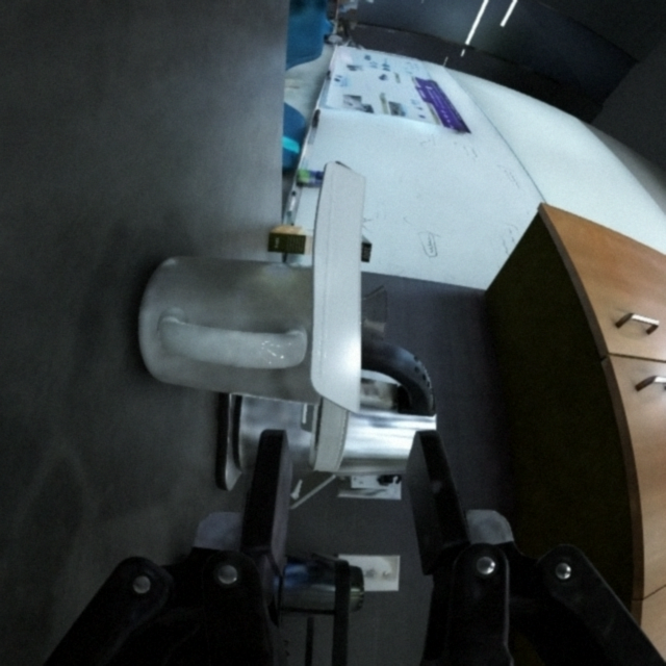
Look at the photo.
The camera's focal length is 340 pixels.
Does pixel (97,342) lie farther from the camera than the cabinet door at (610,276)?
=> no
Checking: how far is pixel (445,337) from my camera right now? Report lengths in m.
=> Pixel (445,337) sits about 0.726 m away.
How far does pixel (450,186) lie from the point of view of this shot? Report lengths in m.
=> Maybe 1.345 m.
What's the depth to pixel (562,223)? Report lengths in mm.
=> About 533 mm from the camera.
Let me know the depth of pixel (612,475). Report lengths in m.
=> Pixel (612,475) sits about 0.329 m away.
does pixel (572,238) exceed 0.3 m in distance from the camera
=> yes
